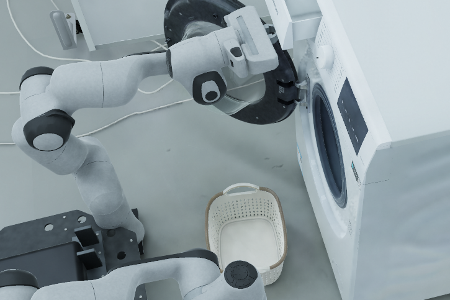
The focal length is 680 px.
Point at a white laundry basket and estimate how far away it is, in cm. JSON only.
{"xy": [240, 236], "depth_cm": 220.7}
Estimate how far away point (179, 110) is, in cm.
253.4
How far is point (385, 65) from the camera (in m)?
1.462
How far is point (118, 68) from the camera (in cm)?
159.9
